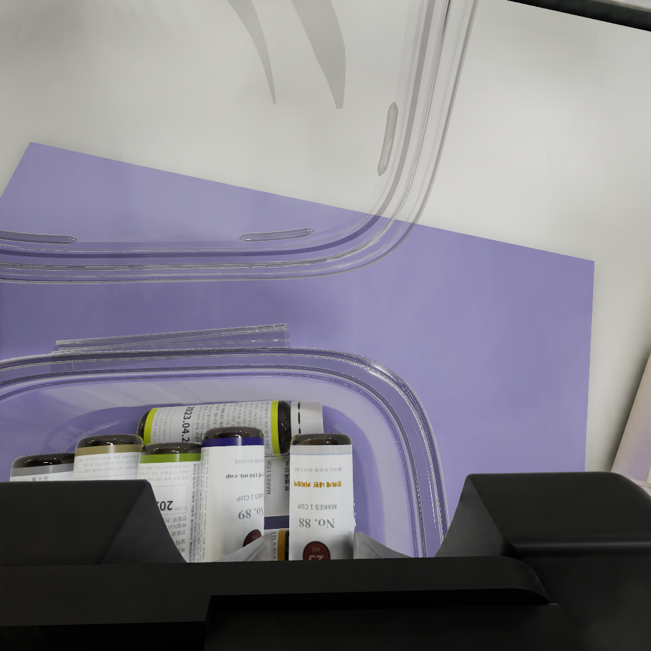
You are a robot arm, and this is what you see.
Looking through the camera, the white bottle at 309,532 is about 14.3 cm away.
From where the picture was taken, the surface at 130,301 is about 21.6 cm away.
In camera coordinates, the surface at 502,88 has a depth of 26.1 cm.
Of the surface at 587,162 and the surface at 590,482, the one nearer the lens is the surface at 590,482.
The direct distance between the surface at 502,88 and the white bottle at 309,532 works out to 27.4 cm.
The depth of the surface at 503,95 is 25.9 cm.
The distance separating the surface at 503,95 and the surface at 590,482 is roughly 27.8 cm.
In camera coordinates, the surface at 630,339 has a depth of 21.5 cm.
